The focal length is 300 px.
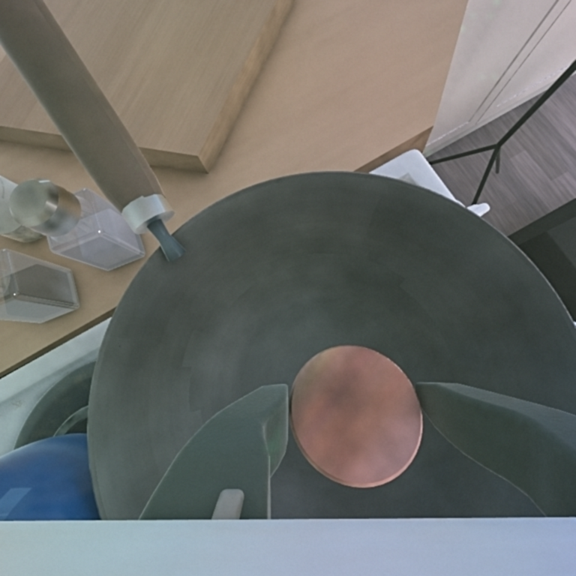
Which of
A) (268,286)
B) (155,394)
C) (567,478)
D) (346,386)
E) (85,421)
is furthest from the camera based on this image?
(85,421)

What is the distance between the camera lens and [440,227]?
0.18m

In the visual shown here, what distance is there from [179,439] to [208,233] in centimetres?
14.1

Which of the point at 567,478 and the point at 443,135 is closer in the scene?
the point at 567,478

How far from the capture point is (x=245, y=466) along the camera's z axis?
64 millimetres

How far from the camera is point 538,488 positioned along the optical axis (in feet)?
0.26

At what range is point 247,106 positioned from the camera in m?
0.31

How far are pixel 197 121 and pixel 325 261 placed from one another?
0.18m

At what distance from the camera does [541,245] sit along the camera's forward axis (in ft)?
3.09

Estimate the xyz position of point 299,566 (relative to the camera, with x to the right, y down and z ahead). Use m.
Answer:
(0.001, 0.032, 0.034)

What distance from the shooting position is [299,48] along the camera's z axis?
0.32m

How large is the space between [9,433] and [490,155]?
1603 millimetres

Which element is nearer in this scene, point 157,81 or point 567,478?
point 567,478

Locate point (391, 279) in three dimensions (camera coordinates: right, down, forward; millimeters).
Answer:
(78, -7, 227)

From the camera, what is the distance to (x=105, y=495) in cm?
15.9

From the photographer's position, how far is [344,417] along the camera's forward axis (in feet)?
0.45

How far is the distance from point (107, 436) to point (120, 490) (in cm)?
3.0
